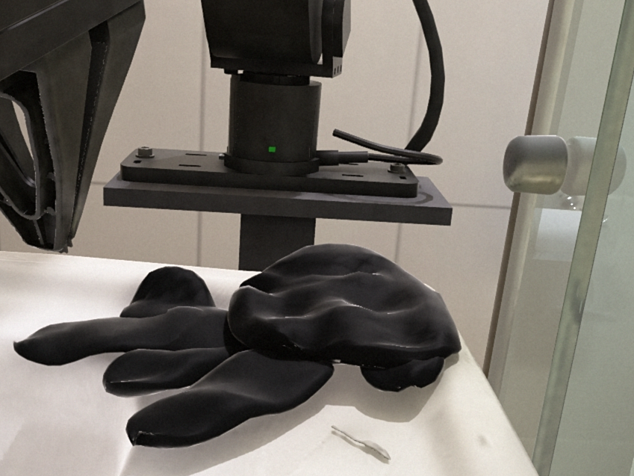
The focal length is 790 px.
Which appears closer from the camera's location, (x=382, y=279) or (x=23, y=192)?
(x=23, y=192)

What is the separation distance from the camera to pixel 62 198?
21.7cm

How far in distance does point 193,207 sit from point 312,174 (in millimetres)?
84

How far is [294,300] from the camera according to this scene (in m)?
0.290

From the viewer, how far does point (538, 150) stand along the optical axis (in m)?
0.329

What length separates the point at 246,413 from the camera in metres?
0.225

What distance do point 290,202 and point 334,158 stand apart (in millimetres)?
58

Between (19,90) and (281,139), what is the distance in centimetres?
33.4

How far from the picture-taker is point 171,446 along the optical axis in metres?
0.215

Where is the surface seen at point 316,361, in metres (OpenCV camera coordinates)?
(0.000, 0.040, 0.258)

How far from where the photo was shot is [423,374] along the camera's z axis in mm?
247

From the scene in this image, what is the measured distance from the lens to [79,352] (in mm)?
262

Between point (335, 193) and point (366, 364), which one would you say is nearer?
point (366, 364)

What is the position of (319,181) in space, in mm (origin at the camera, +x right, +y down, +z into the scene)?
(1, -37, 523)

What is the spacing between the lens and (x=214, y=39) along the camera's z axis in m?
0.493

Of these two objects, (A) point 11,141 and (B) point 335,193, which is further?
(B) point 335,193

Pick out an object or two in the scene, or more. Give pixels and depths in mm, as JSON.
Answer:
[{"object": "grey knob", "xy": [528, 164], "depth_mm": 328}, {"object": "black glove", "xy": [332, 285], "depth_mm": 297}]

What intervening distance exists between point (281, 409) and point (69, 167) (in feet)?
0.302
